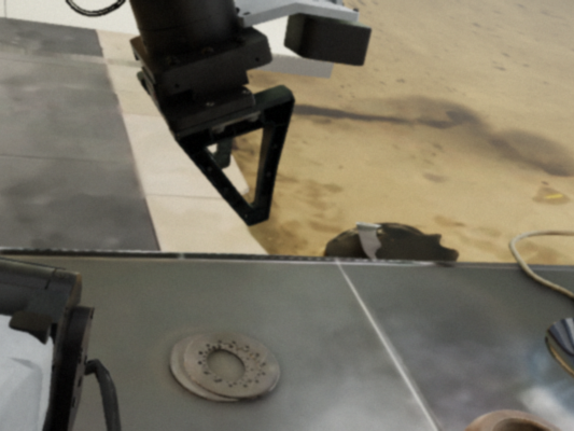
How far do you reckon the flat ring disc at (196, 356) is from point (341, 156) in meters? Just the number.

0.95

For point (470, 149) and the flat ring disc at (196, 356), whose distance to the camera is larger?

point (470, 149)

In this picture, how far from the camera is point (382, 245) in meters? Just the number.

1.34

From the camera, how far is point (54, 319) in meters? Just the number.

0.24

